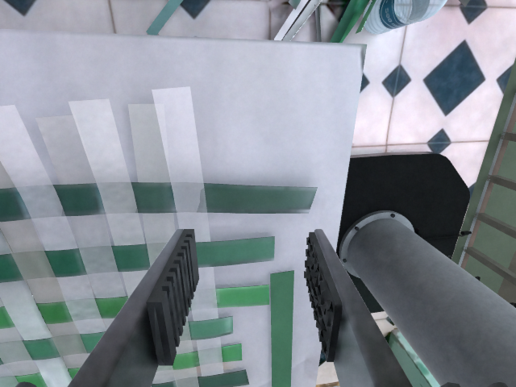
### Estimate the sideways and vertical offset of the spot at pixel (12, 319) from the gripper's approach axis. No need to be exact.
15 centimetres to the left and 7 centimetres down

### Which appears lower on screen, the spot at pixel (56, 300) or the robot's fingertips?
the spot at pixel (56, 300)

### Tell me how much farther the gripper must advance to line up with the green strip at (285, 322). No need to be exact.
6 centimetres

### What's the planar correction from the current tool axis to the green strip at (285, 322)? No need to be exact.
2 centimetres to the right and 11 centimetres down

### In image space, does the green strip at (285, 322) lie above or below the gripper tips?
below

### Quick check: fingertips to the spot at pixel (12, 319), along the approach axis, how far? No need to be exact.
4 centimetres

